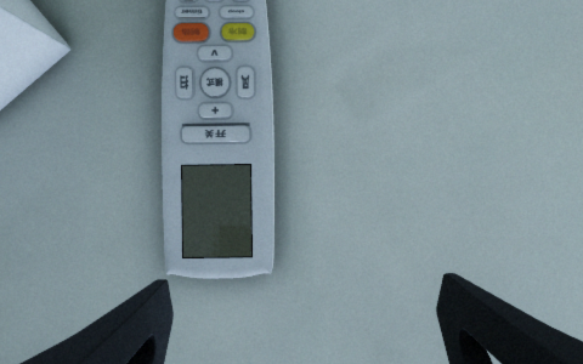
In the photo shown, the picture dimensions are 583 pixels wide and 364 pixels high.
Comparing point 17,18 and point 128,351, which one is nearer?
point 128,351

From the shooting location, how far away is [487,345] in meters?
0.084

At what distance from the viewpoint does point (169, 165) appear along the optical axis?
6.70 inches

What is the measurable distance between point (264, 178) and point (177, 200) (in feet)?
0.125

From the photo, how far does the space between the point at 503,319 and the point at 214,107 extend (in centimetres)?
13.1

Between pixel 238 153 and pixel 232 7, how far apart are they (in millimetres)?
62

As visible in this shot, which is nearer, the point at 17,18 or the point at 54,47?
the point at 17,18

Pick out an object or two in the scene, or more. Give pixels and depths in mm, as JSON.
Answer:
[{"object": "white remote", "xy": [198, 226], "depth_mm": 170}]

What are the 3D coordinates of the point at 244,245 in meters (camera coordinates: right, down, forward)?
(-0.020, 0.027, 0.170)

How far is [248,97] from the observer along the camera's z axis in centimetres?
17.0

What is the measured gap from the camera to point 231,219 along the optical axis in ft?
0.558

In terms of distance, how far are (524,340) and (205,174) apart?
13.0cm

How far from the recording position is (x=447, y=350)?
0.344 feet

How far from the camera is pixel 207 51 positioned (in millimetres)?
169

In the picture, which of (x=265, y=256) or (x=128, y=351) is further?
(x=265, y=256)

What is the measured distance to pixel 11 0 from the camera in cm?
16.1

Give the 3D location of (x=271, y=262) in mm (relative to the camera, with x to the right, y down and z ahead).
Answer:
(-9, 35, 172)

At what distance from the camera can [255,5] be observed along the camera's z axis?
0.557 ft
